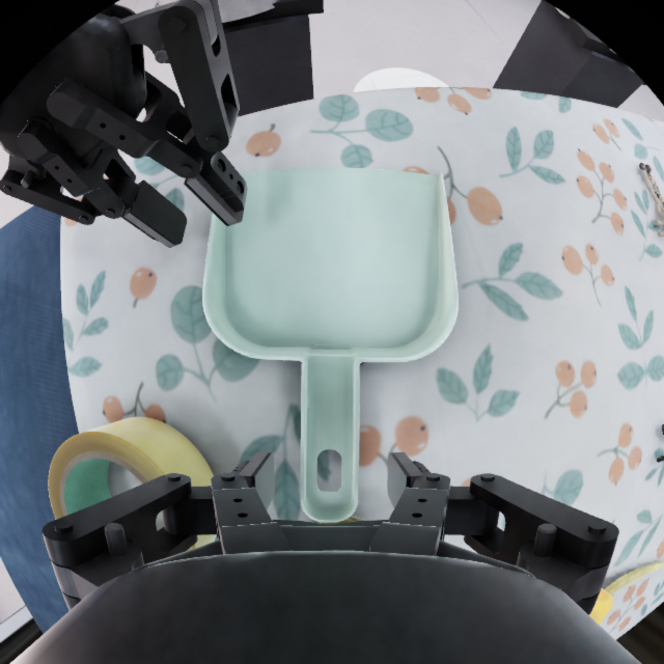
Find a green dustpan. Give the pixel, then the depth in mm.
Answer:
[335, 275], 189 mm

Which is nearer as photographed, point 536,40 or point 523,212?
point 523,212

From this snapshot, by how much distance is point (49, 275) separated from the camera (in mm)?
192

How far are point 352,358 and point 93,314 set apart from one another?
0.581 ft

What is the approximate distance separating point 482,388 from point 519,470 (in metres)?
0.064

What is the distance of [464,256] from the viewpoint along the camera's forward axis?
19.3cm

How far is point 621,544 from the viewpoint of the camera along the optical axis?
17.3 cm

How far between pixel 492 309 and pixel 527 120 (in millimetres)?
174

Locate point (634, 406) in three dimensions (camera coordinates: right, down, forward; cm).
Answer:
(24.2, 5.9, 18.5)

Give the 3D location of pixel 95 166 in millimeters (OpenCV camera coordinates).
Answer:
(-104, -73, 108)

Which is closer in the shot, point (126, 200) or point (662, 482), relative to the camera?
point (126, 200)

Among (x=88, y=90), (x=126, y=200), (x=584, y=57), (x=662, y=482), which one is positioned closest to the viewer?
(x=88, y=90)

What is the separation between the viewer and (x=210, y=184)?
129 millimetres

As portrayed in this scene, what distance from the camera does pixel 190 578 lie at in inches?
0.77

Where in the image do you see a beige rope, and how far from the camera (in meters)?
(647, 173), 0.198 meters

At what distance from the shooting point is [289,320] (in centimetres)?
18.7

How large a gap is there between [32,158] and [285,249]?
143 mm

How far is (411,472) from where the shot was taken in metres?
0.115

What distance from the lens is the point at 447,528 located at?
0.094 metres
